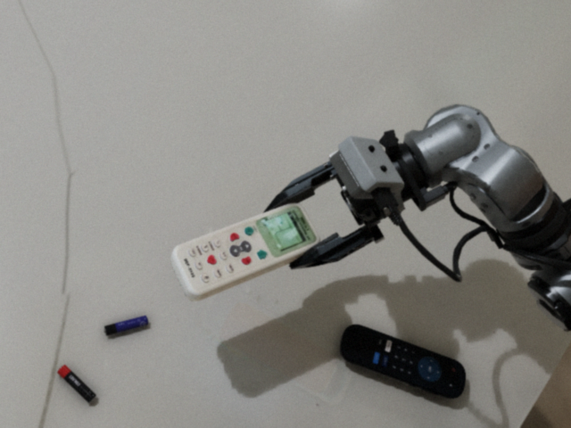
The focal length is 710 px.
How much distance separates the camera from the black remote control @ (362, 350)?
about 745 mm
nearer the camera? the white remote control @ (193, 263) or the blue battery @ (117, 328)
the white remote control
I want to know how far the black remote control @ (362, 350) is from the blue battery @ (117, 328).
about 252 mm
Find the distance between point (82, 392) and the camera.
about 666 mm
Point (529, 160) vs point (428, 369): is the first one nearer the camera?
yes
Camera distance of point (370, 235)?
about 632 mm
